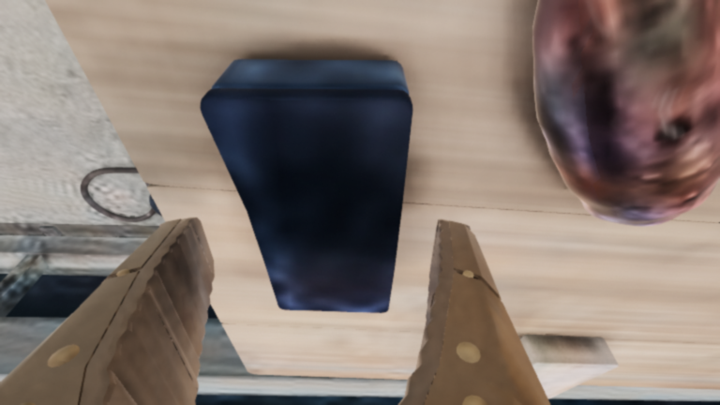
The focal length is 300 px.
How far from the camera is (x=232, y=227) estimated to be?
0.162 m

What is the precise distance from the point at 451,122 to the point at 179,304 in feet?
0.371

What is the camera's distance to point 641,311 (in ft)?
0.756

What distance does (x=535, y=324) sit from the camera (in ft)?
0.814

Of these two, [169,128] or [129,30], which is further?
[169,128]

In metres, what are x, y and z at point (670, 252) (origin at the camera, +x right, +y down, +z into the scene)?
(0.183, 0.030, 0.176)

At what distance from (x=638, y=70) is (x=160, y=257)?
0.132m

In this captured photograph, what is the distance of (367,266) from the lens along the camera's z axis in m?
0.133

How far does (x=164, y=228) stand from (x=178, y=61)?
0.186ft

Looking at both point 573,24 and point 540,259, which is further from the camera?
point 540,259

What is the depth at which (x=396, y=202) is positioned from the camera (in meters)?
0.105

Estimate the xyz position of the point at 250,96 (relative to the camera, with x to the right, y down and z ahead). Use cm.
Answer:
(-2.9, -2.8, 7.9)

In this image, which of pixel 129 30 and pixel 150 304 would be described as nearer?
pixel 150 304

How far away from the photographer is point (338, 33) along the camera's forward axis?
0.095 meters

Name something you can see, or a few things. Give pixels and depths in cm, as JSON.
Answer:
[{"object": "dark blue block", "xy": [311, 118], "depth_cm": 8.2}]

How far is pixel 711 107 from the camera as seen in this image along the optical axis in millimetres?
75

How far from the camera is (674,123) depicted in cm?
7.5

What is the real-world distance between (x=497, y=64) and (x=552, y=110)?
0.025 metres
